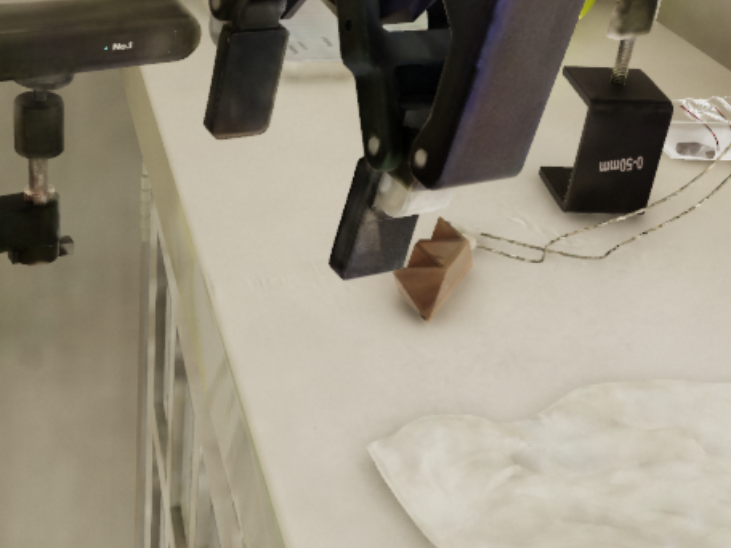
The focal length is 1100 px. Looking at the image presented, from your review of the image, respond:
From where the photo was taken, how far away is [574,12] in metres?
0.248

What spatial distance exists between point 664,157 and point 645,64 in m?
0.178

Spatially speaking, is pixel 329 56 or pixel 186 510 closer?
pixel 329 56

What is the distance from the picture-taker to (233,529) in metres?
0.559

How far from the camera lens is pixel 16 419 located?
106.4 cm

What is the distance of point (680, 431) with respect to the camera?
45.5 cm

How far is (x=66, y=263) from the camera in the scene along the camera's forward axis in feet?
3.246

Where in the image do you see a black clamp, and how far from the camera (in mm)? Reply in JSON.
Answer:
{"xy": [616, 172], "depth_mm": 619}

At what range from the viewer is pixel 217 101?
1.132 ft

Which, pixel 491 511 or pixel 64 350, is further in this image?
pixel 64 350

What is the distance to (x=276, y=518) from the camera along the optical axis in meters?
0.403

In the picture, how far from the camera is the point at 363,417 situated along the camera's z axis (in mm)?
453

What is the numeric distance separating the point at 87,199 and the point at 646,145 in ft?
1.741

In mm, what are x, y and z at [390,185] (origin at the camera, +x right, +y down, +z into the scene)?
(6, -23, 283)

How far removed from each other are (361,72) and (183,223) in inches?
13.11

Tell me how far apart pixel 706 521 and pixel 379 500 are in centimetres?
11.9

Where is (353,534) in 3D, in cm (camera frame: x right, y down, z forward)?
(-0.4, 9.3, 39.6)

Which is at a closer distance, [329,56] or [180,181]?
[180,181]
